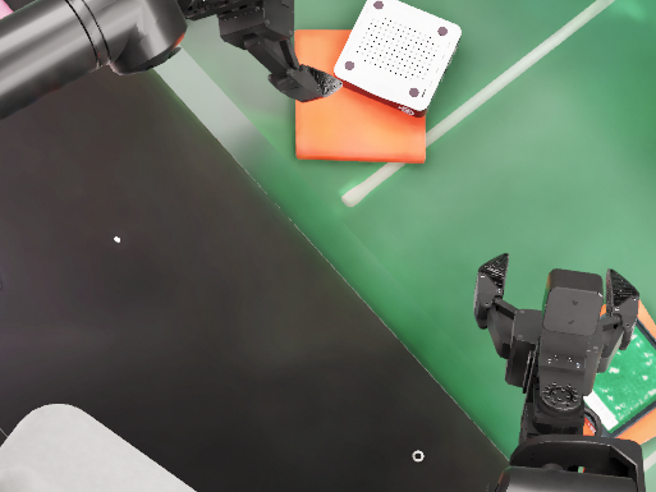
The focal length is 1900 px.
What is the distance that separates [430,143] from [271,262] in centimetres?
20.4

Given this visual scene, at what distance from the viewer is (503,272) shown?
1.759 metres

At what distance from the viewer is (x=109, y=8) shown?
158.9 centimetres

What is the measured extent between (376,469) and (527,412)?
0.267 metres

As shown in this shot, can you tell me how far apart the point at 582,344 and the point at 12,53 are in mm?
533

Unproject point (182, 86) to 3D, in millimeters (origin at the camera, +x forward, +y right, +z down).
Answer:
(1943, -149, -163)

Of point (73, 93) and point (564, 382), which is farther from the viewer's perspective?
point (73, 93)

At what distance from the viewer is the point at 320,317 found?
6.126 feet

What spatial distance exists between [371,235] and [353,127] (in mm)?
113

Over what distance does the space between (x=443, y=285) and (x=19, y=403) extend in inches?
16.90

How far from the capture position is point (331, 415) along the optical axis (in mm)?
1837

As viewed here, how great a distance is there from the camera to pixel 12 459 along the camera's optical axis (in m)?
1.081

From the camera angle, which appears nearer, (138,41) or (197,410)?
(138,41)

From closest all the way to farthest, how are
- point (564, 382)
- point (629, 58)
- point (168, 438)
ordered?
point (564, 382) → point (168, 438) → point (629, 58)

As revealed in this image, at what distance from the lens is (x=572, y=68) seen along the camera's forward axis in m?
1.949

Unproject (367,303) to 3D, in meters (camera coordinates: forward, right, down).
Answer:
(1.874, 0.039, 0.057)

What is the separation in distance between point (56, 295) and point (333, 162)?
1.005ft

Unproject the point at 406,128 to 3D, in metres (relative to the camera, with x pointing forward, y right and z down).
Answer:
(1.915, 0.079, -0.119)

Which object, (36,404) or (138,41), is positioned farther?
(36,404)

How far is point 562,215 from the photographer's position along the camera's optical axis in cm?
190.1

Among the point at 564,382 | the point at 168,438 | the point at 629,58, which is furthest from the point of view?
the point at 629,58

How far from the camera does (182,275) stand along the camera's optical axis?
1.880 metres

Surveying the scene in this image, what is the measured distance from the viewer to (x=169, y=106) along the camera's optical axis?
193.4 centimetres
